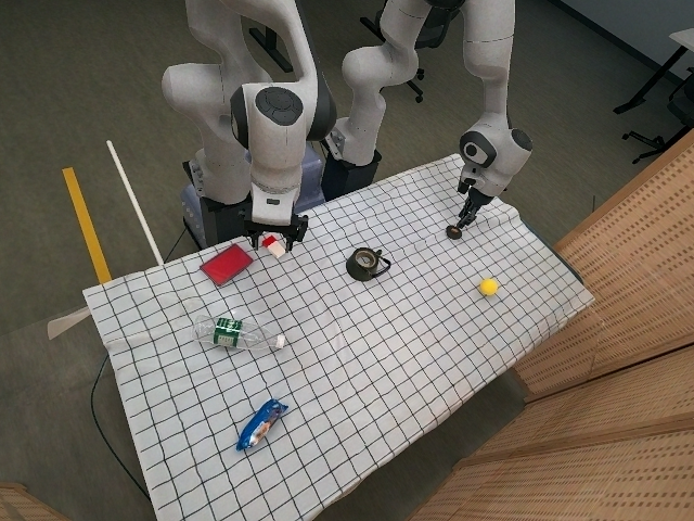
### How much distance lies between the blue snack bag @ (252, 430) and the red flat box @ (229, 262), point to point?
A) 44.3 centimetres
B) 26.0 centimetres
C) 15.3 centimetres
A

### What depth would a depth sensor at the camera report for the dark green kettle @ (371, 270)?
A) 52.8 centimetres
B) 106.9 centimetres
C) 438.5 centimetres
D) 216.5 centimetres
B

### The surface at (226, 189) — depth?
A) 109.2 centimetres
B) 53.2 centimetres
A

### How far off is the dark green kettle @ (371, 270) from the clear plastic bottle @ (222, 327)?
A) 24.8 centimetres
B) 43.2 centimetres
B

